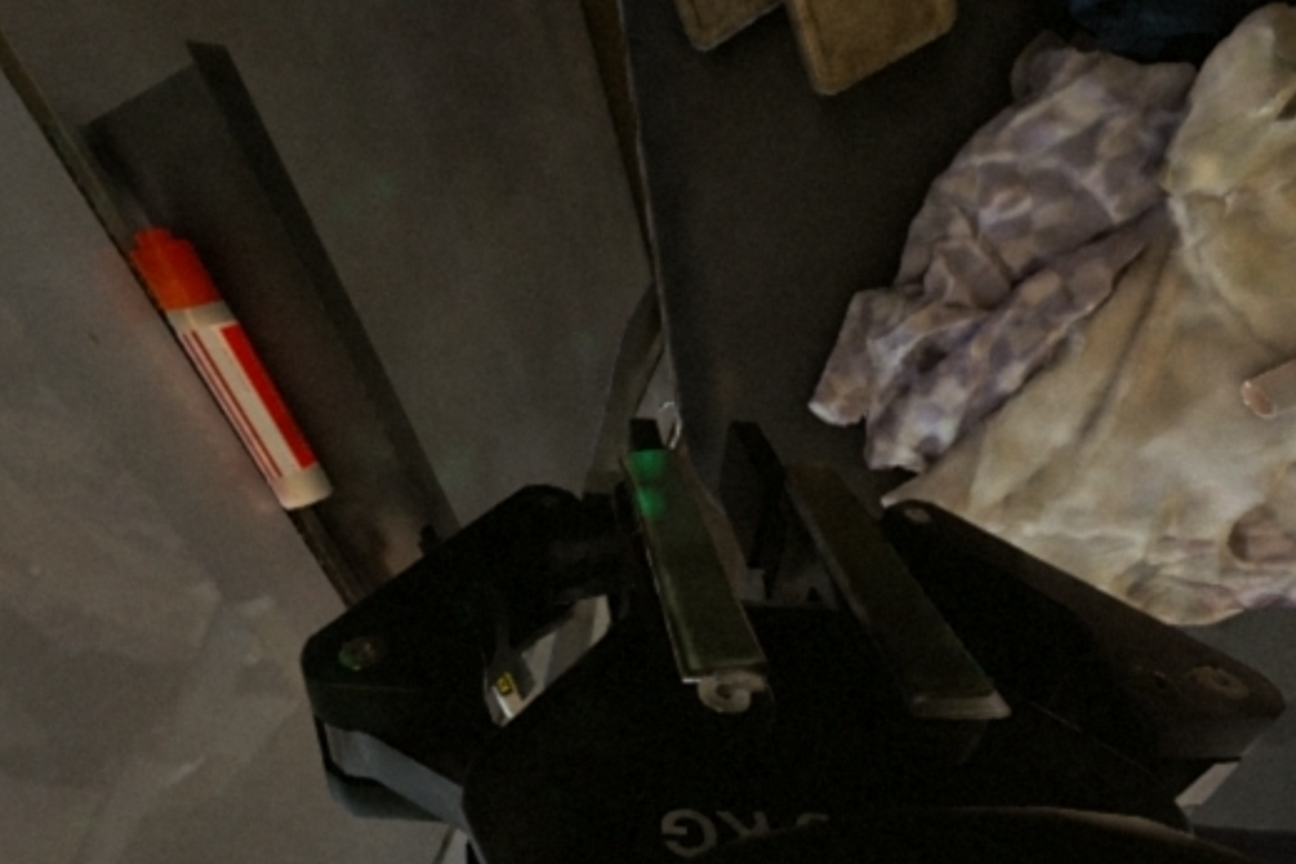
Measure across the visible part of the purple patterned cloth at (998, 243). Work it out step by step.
Actual span ≈ 8.8 cm
Endpoints: (926, 194), (1093, 308)
Span in pixels = √((1093 − 926)² + (308 − 194)²) = 202 px
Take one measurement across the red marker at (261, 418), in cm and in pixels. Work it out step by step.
Actual span ≈ 9.5 cm
Endpoints: (194, 307), (311, 501)
Span in pixels = √((311 − 194)² + (501 − 307)²) = 227 px
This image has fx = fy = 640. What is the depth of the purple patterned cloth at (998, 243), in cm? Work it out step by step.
Depth = focal length × actual span / span in pixels = 640 × 8.8 / 202 = 27.9 cm
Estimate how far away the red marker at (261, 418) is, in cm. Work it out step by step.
Depth = focal length × actual span / span in pixels = 640 × 9.5 / 227 = 26.8 cm
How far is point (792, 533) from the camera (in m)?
0.119
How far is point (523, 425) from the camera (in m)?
0.560
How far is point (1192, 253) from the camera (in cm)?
25.8
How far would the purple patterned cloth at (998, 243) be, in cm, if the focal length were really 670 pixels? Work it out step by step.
Depth = focal length × actual span / span in pixels = 670 × 8.8 / 202 = 29.2 cm
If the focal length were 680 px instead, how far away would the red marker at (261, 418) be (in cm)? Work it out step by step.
Depth = focal length × actual span / span in pixels = 680 × 9.5 / 227 = 28.5 cm
